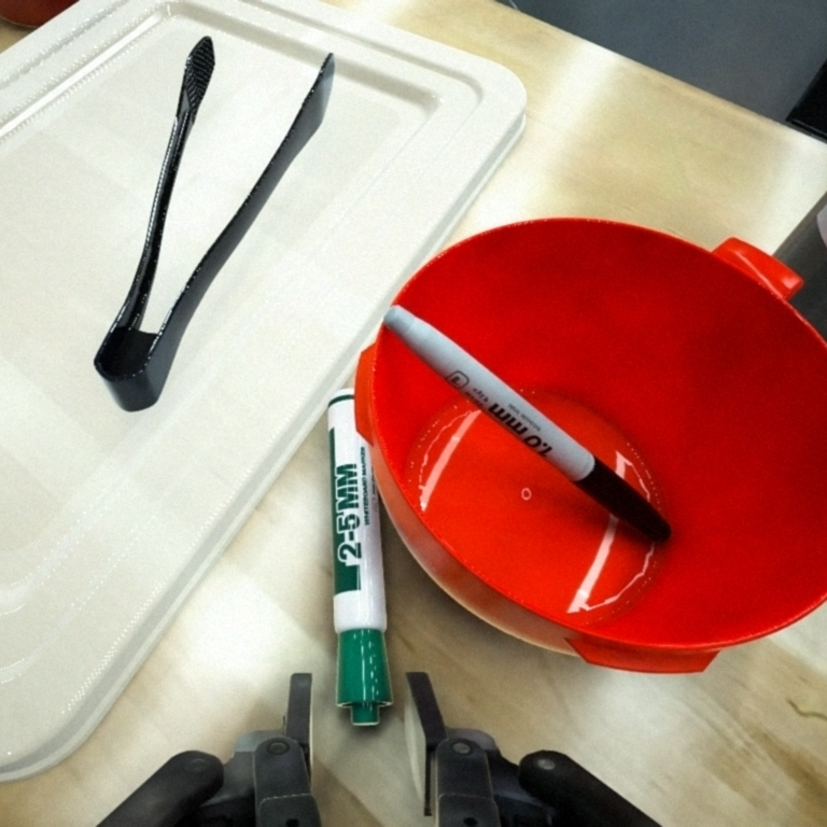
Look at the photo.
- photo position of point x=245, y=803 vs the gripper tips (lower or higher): lower
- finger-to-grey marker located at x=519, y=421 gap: 4.0 inches
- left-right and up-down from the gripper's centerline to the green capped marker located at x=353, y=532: left: 0.0 inches, then up: 1.8 inches
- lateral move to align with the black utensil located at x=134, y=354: left: 3.4 inches
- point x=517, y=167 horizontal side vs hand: right
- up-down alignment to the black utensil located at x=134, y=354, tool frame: up: 4.3 inches
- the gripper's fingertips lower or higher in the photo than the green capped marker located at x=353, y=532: lower
